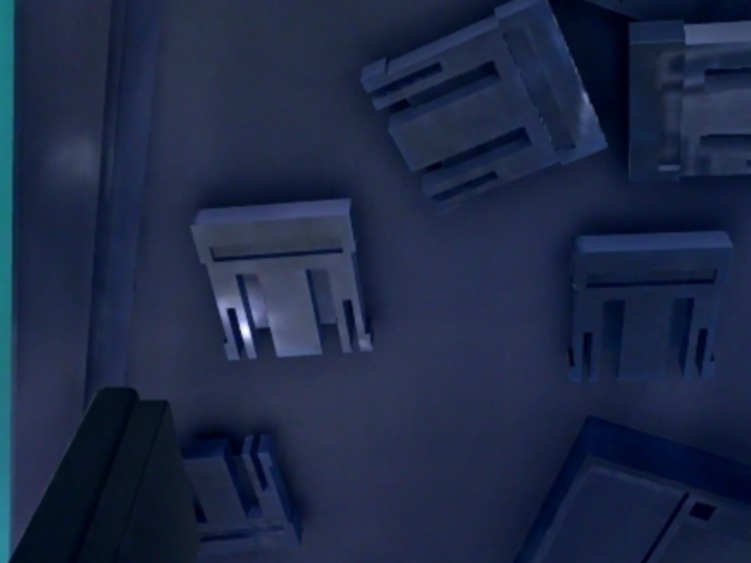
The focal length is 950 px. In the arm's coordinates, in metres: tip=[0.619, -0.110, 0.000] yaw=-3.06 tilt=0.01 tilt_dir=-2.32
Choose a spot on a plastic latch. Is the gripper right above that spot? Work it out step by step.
Plastic latch: pixel (643, 315)
Where the gripper would land: (469, 311)
Gap right in the image ≈ 0.021 m
Gap up in the image ≈ 0.002 m
Image right, in the arm's axes = (cos(yaw), sin(yaw)) = (cos(-3.06), sin(-3.06)) = (-0.997, -0.082)
Image up, in the arm's axes = (-sin(yaw), cos(yaw)) = (0.082, -0.997)
Move = gap right × image right + gap up × image up = 0.021 × (-0.997, -0.082) + 0.002 × (0.082, -0.997) = (-0.021, -0.004) m
Target = tip + move = (0.619, -0.110) + (-0.021, -0.004) = (0.598, -0.114) m
Distance to move = √((-0.021)² + (-0.004)²) = 0.021 m
Lined up (within 0.02 m)? 0.021 ≥ 0.02, so no
